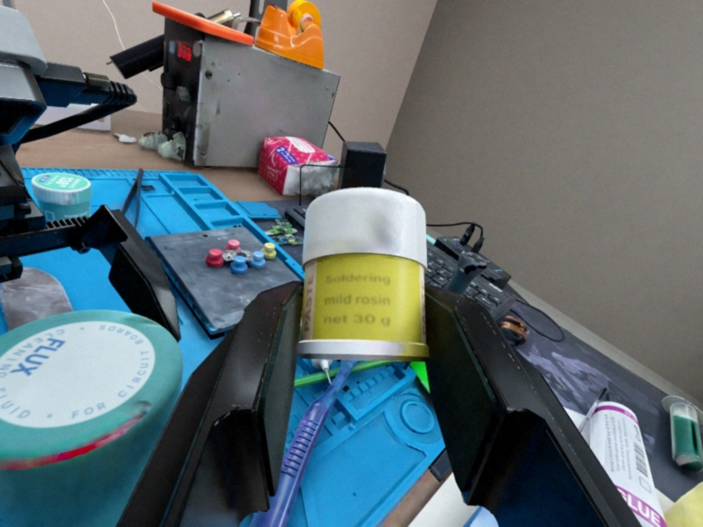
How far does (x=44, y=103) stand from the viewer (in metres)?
0.11

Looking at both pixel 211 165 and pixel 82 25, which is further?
pixel 82 25

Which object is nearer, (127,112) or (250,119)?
(250,119)

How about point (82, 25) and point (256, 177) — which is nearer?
point (256, 177)

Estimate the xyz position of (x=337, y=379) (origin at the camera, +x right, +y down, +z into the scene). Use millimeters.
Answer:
(-9, 74, 216)

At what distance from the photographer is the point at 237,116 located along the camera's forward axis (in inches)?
18.81

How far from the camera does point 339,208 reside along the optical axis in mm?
82

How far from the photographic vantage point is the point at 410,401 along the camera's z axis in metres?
0.24

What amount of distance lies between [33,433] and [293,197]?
0.44 meters

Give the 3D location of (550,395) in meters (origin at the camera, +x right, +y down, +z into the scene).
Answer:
(0.036, 0.024, 0.061)

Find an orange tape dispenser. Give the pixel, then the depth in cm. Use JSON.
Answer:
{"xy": [300, 46], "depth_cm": 48.4}

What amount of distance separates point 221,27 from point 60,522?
46.2 centimetres

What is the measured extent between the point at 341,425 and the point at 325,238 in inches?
6.66

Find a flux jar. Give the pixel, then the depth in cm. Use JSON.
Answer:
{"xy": [336, 296], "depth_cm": 7.7}

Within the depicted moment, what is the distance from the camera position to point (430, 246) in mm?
452

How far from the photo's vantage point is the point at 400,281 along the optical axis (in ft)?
0.26

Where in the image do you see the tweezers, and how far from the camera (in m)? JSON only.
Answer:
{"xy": [127, 202], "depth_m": 0.342}

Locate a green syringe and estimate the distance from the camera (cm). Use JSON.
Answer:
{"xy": [688, 445], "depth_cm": 26.5}

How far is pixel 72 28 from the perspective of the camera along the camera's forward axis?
1.32 metres

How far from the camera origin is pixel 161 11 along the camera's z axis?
0.41 metres

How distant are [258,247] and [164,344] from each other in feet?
0.68
